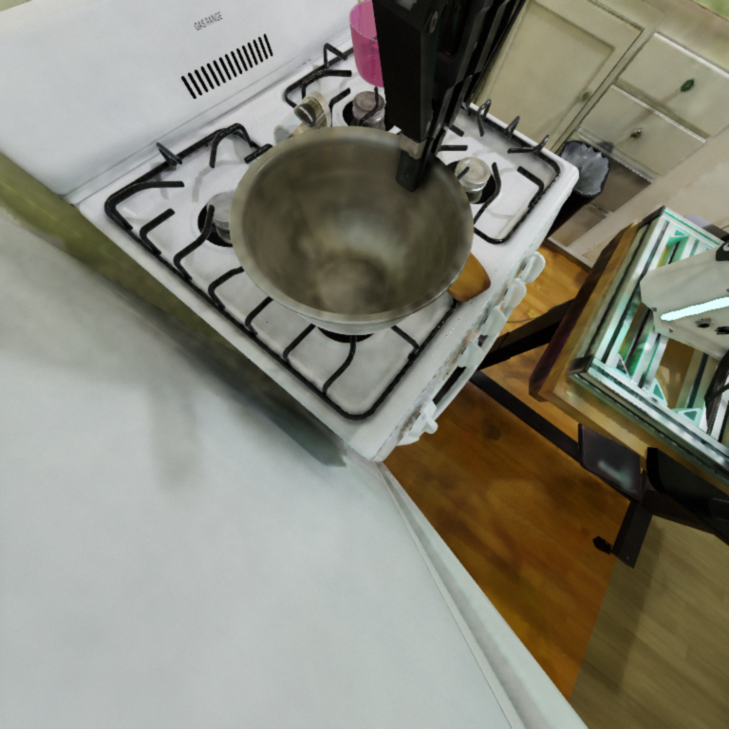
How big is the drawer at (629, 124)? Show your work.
Physical span: about 45.5 cm
Edge pixels: (596, 103), (684, 158)
Span in pixels = sqrt((684 - 596)^2 + (158 - 103)^2) = 104 px
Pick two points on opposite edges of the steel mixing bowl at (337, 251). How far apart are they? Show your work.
Physical span: about 17.7 cm
Edge pixels: (250, 165), (451, 286)
Span in pixels = sqrt((451 - 250)^2 + (286 - 165)^2) = 235 px
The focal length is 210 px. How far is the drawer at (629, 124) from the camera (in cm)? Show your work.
Depth = focal length * physical span / span in pixels = 210 * 45.5 / 104 = 91.9 cm
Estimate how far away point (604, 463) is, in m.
0.390
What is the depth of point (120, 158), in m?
0.290
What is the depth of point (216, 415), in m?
0.187
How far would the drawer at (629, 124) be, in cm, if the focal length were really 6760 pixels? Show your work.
Depth = focal length * physical span / span in pixels = 6760 * 45.5 / 104 = 2957.5 cm
